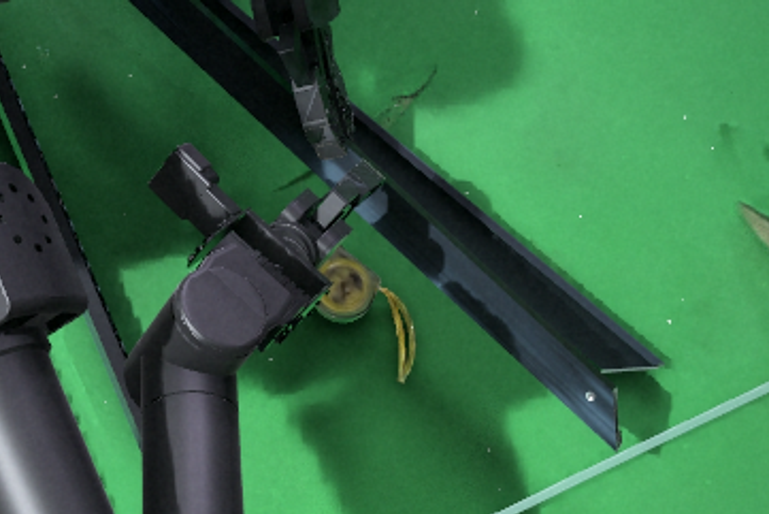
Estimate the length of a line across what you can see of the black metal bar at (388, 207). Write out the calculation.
True size: about 4.5 cm
Endpoints: (373, 225), (404, 191)
Size in pixels = sqrt((404 - 373)^2 + (225 - 191)^2) = 46 px
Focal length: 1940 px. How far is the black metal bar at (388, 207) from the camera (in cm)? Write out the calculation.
Distance = focal length * true size / size in pixels = 1940 * 4.5 / 46 = 189.8 cm
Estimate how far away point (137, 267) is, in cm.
182.4
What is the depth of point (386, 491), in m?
1.82
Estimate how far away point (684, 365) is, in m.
1.89
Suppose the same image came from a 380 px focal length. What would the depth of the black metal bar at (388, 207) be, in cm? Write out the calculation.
Distance = focal length * true size / size in pixels = 380 * 4.5 / 46 = 37.2 cm
